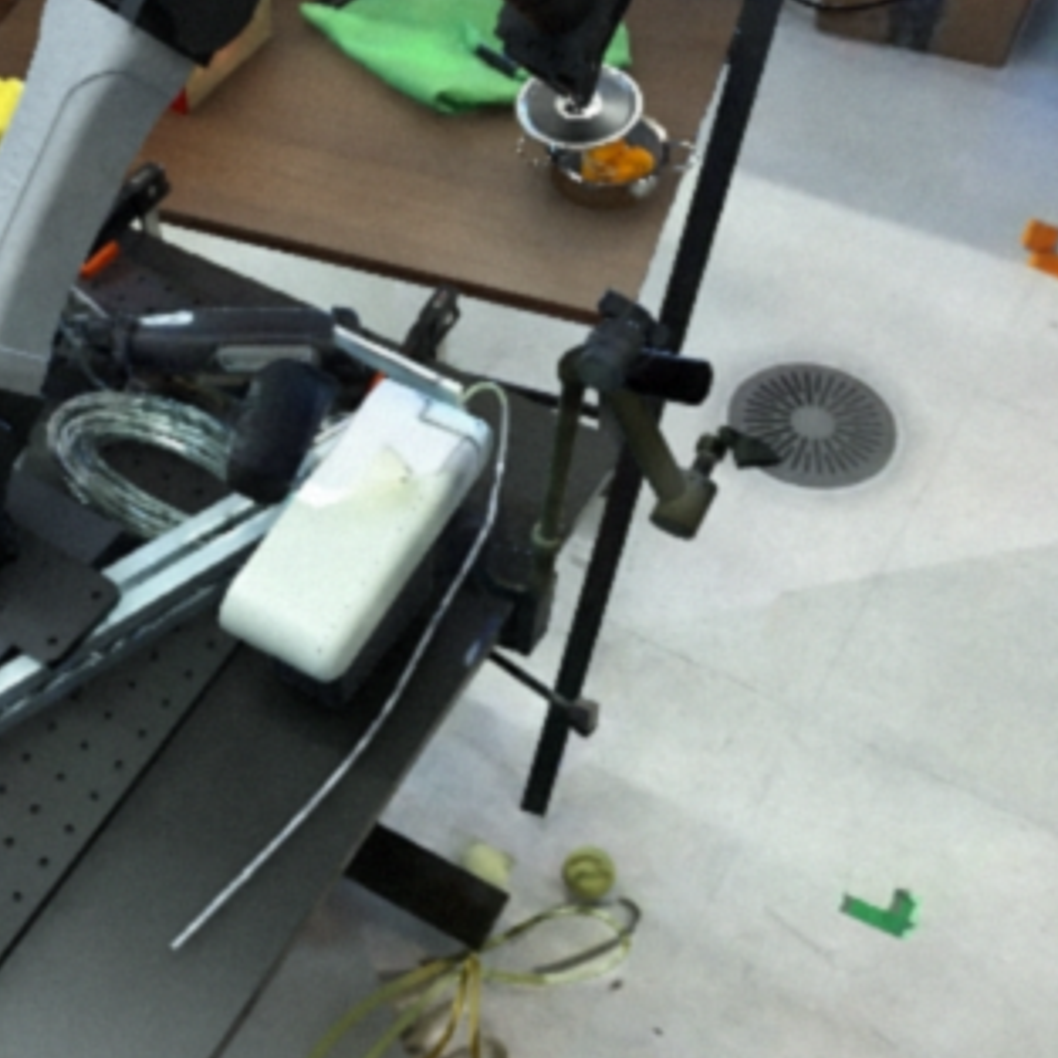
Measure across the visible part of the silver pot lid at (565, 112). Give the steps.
Actual span ≈ 9.8 cm
Edge pixels: (517, 121), (641, 99)
Apparent span = √((641 - 517)² + (121 - 99)²) = 126 px
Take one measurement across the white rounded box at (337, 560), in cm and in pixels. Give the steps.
Actual span ≈ 20.5 cm
Edge pixels: (287, 679), (422, 366)
Apparent span = √((422 - 287)² + (679 - 366)²) = 341 px
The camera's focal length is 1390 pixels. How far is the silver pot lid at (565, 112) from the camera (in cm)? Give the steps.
Distance from the camera = focal length × actual span / apparent span = 1390 × 9.8 / 126 = 108.1 cm
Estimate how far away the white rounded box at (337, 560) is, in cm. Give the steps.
Distance from the camera = focal length × actual span / apparent span = 1390 × 20.5 / 341 = 83.6 cm
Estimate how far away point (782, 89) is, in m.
2.290
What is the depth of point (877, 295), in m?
2.054
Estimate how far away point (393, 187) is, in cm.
114.1
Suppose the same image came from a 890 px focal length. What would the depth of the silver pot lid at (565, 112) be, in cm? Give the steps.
Distance from the camera = focal length × actual span / apparent span = 890 × 9.8 / 126 = 69.2 cm
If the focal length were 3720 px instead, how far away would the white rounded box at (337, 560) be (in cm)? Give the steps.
Distance from the camera = focal length × actual span / apparent span = 3720 × 20.5 / 341 = 223.6 cm
